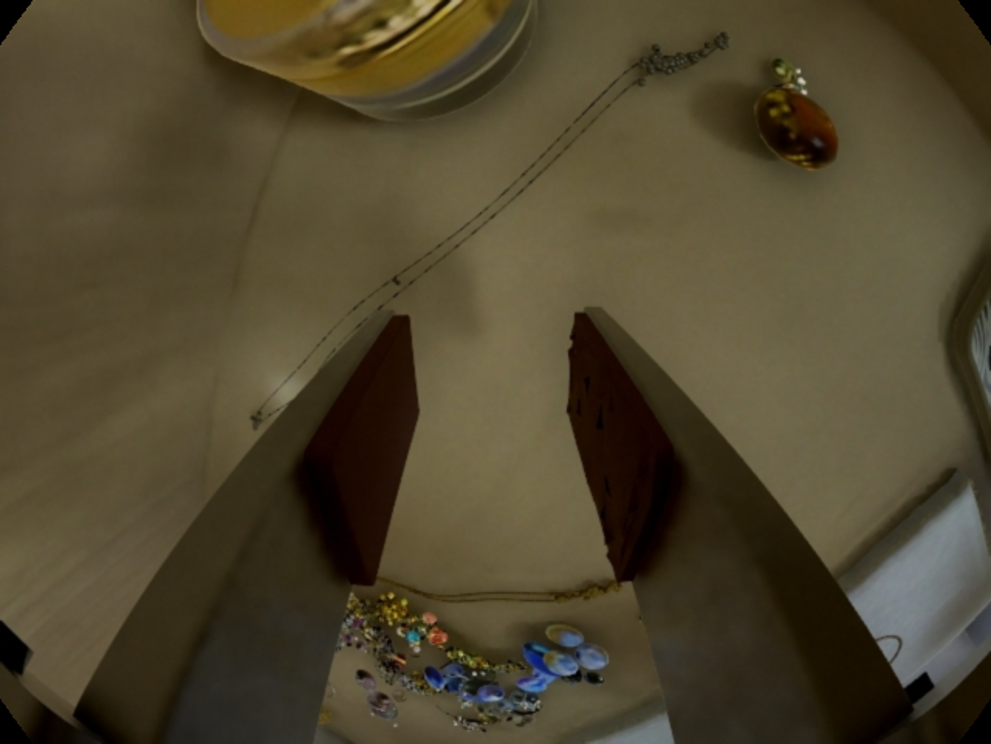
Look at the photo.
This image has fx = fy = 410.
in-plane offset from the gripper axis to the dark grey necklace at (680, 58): Right 4.8 centimeters, up 7.1 centimeters
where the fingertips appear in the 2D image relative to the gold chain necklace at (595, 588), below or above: Above
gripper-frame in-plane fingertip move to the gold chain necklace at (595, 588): Right 3.6 centimeters, down 9.2 centimeters
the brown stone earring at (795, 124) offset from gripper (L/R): Right 6.7 centimeters
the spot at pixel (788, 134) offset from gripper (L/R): Right 6.6 centimeters
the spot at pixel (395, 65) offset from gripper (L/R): Left 1.8 centimeters
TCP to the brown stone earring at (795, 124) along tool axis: 0.8 centimeters
